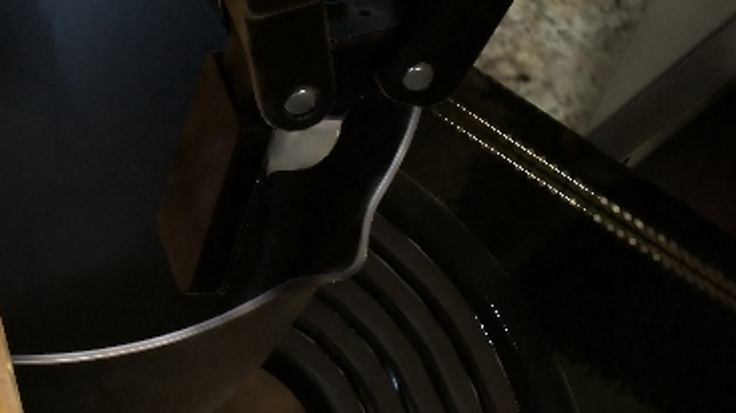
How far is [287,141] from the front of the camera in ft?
0.866

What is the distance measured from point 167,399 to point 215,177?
115 mm

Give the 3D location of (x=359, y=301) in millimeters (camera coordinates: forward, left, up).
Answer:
(470, 2, -27)

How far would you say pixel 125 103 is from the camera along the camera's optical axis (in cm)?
45.8

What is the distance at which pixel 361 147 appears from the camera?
0.423 m

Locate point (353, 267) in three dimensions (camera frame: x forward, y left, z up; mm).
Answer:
(353, 3, -13)

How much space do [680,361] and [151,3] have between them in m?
0.197

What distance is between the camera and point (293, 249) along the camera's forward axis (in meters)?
0.450

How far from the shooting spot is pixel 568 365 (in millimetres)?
504

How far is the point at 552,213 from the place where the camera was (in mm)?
527

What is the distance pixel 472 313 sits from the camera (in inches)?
19.06

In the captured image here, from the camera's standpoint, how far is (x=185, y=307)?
0.435 meters

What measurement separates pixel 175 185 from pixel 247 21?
2.00 inches

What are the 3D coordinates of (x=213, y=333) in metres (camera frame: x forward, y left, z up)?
(0.339, 0.032, -0.026)

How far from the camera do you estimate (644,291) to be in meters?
0.528

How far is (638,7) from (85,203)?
0.296 m
